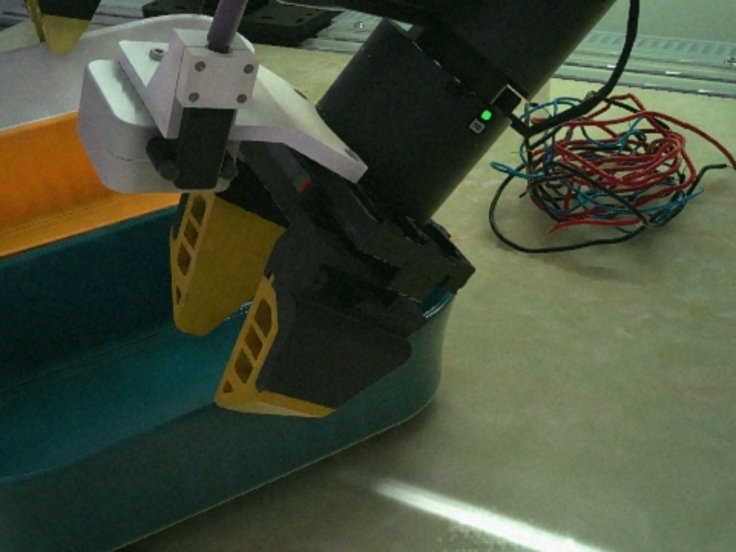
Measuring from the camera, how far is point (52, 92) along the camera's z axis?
75.7cm

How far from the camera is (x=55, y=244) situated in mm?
469

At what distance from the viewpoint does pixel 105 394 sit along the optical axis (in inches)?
18.33

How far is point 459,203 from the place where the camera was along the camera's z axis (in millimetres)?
610

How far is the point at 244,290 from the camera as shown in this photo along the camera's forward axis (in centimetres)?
37.2

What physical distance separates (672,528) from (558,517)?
44mm

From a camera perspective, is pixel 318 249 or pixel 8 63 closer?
pixel 318 249

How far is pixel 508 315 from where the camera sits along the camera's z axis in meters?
0.504

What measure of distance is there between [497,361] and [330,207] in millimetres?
200

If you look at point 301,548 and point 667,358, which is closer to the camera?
point 301,548

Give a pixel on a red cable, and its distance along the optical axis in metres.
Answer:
(623, 120), 0.554 metres

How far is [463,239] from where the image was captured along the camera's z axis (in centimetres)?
57.2

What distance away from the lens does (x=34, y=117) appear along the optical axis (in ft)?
2.486

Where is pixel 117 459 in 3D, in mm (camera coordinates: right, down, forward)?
(-93, 68, 346)

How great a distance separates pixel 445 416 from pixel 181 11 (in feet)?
2.111

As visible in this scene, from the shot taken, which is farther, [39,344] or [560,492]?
[39,344]

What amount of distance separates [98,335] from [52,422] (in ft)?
0.193

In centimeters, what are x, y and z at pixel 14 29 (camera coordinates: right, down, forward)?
(-38.2, -26.6, 100.1)
